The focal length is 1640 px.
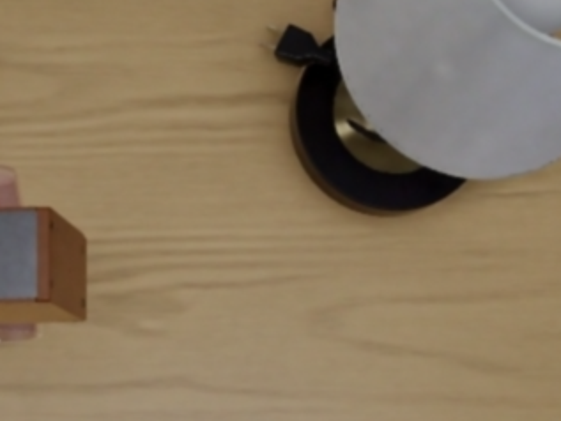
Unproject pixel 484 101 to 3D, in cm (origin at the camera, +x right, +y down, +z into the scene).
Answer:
(9.7, -5.2, 79.6)

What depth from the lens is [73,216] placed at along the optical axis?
1.055m

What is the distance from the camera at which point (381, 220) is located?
3.588 ft

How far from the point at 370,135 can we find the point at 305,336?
0.138 metres

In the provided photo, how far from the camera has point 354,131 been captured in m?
1.067

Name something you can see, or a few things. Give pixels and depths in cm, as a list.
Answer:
- table lamp (397,121): 85.9 cm

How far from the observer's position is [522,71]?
29.82 inches

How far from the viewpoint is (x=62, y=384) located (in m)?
1.035

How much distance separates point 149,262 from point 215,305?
0.166ft

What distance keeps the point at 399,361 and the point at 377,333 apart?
23mm

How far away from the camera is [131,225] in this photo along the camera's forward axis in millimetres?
1062

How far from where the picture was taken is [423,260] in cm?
109.4

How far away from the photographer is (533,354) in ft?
3.599

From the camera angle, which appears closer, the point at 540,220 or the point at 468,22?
the point at 468,22

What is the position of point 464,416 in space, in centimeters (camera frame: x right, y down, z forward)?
(12.1, 13.5, 108.0)

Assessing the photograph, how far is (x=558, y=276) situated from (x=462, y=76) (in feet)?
1.167
